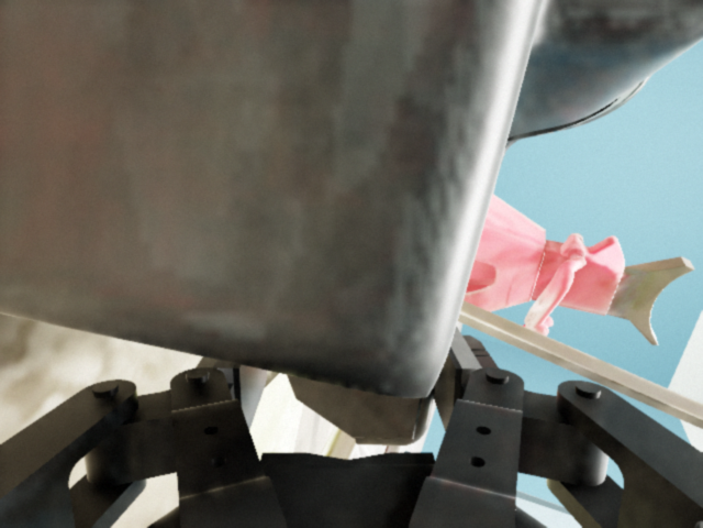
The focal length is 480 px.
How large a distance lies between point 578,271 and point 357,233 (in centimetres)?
49.3

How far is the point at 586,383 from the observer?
106 mm

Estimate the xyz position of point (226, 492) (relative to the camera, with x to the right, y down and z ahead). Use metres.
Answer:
(-0.017, 0.030, 0.064)

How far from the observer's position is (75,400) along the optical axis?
0.100 m

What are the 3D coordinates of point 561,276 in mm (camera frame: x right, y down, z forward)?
(204, 12, 466)

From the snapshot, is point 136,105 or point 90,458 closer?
point 136,105

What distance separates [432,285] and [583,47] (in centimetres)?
6.7

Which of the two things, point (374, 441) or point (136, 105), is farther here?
point (374, 441)

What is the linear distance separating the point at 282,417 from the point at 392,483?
27.1 cm

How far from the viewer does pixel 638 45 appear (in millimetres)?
89

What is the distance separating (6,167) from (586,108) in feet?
0.382

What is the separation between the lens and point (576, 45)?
9.1 centimetres

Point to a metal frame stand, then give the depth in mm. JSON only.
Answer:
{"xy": [471, 318], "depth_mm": 378}

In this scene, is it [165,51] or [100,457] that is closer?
[165,51]

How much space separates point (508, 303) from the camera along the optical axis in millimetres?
516

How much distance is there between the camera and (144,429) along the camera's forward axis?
103mm

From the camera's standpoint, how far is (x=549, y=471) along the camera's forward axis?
106 mm

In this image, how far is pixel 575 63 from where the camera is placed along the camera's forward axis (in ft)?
0.311
